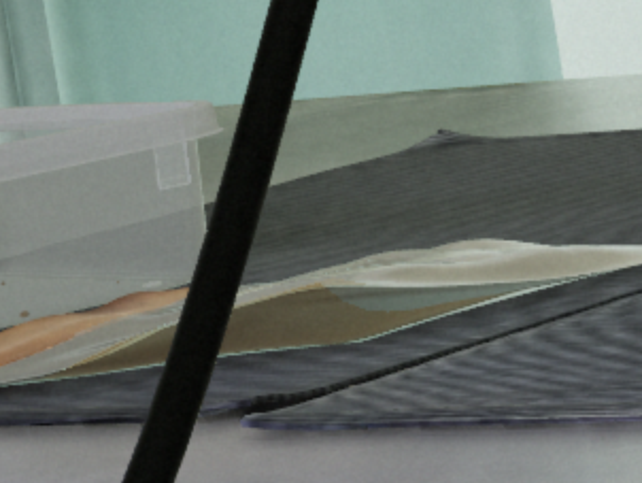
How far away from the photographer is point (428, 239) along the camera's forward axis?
143.0 cm

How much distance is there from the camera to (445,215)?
4.856 feet

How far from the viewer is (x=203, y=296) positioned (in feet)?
1.738

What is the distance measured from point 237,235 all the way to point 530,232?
0.874m

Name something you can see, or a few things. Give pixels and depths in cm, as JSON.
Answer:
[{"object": "clear container", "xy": [56, 201], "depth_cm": 137.9}]

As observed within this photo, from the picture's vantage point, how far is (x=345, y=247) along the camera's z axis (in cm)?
144.2

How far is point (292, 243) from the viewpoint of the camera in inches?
58.06

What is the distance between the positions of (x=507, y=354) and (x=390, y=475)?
132 millimetres

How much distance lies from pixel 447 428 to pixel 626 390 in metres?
0.039

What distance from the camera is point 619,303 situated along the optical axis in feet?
4.054

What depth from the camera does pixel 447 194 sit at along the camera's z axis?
1535mm

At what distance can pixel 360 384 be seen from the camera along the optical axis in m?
1.190

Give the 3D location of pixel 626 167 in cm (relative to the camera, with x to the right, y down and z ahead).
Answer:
(9.1, -2.2, 152.9)

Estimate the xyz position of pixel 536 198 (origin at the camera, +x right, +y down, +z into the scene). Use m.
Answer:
(0.062, -0.012, 1.484)
